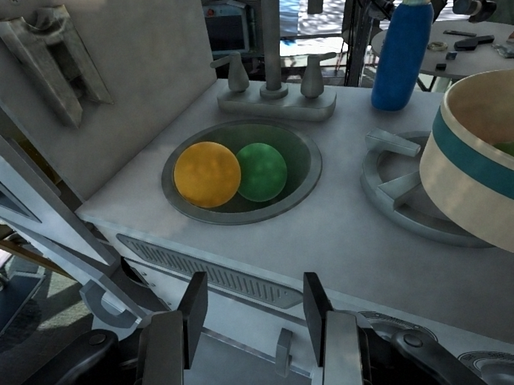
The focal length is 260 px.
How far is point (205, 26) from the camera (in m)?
0.377
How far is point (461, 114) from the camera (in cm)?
19.9
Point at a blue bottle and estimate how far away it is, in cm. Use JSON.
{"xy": [409, 24], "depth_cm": 25.6}
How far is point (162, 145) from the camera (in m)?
0.313
